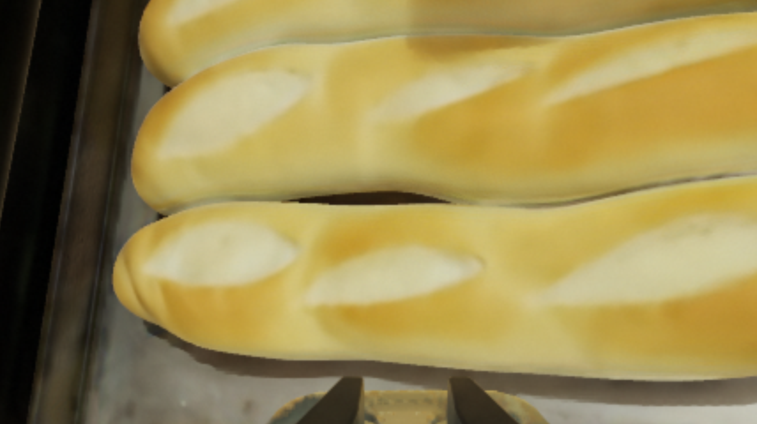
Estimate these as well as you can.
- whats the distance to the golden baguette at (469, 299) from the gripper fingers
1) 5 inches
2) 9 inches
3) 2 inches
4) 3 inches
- 1)
